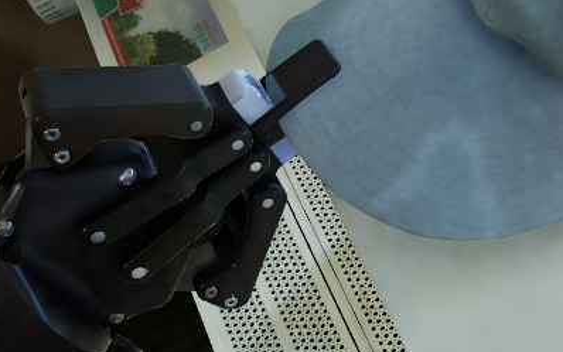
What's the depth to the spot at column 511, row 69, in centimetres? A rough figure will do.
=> About 36cm.
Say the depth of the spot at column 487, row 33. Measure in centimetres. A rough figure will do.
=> Maybe 37cm.
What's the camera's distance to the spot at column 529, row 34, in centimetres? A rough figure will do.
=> I'd say 35cm.
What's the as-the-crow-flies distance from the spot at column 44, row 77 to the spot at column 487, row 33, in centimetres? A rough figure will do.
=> About 15cm.
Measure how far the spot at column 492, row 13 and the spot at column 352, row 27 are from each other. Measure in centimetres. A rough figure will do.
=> Around 6cm.
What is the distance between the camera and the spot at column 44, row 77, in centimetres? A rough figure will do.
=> It's about 36cm away.
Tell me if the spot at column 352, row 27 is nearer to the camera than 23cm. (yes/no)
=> no
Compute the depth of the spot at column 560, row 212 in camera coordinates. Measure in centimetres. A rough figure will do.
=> 35cm from the camera.
